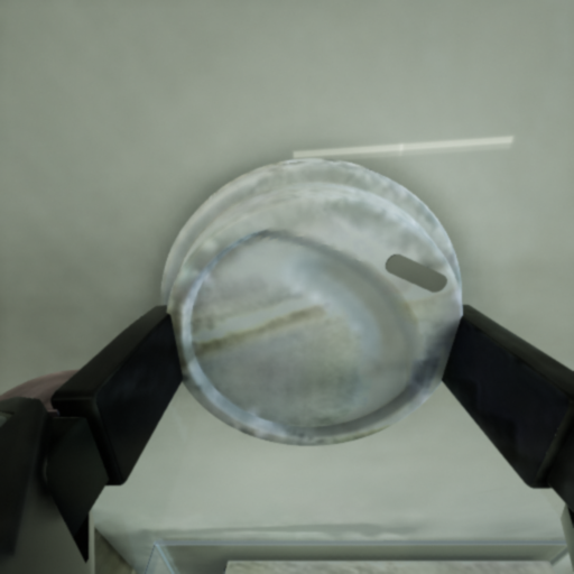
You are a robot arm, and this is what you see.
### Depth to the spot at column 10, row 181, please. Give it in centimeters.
7.7 cm

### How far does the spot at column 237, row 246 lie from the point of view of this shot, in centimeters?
6.4 cm

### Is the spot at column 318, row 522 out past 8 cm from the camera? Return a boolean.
true

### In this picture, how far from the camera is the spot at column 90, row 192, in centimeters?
7.9 cm

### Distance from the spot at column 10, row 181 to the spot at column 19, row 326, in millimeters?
57 mm

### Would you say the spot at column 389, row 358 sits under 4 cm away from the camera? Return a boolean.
false

